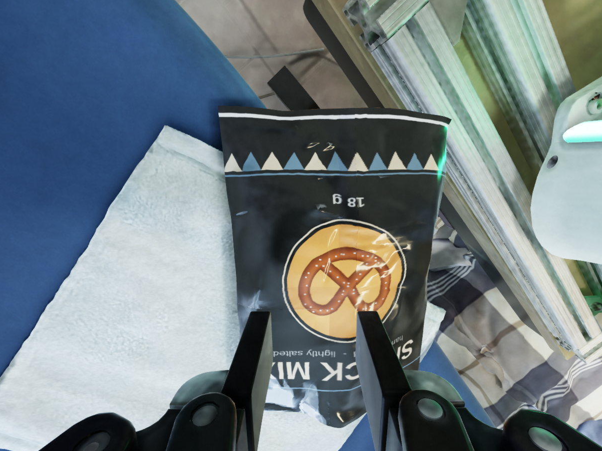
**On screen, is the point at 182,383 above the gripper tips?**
No.

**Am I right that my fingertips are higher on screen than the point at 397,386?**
Yes.

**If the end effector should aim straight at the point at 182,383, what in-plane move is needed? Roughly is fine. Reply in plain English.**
For a straight-on approach to the point at 182,383, shift the end effector 0.08 m left and 0.08 m down.

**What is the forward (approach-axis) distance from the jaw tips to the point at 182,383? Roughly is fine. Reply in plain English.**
Along the gripper's pointing direction, the point at 182,383 lies ahead of the fingertips by 0.06 m.

